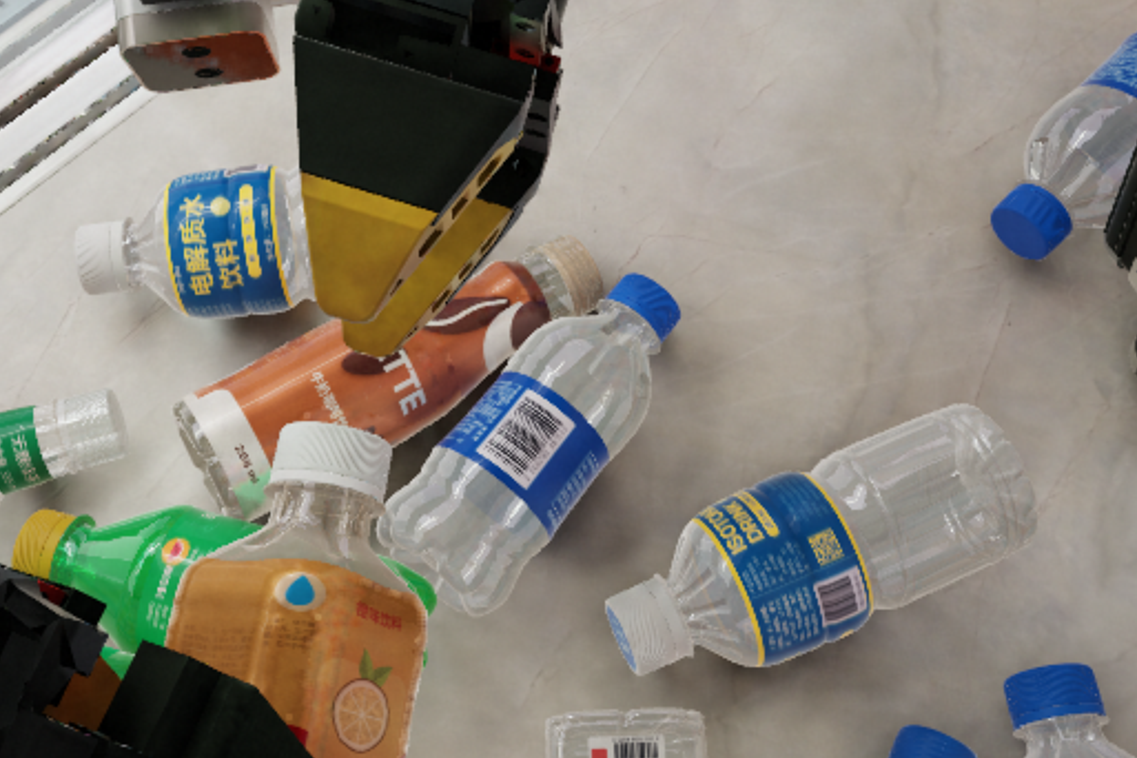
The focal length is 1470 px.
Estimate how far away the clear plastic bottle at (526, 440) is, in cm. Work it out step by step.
Real span: about 5.5 cm
Opposite edges: (478, 400), (584, 490)
Span in pixels = sqrt((584 - 478)^2 + (490 - 400)^2) = 139 px
Depth = focal length * real span / span in pixels = 1470 * 5.5 / 139 = 58.2 cm
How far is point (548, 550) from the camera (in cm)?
59.8
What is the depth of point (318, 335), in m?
0.588
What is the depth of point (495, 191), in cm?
45.3
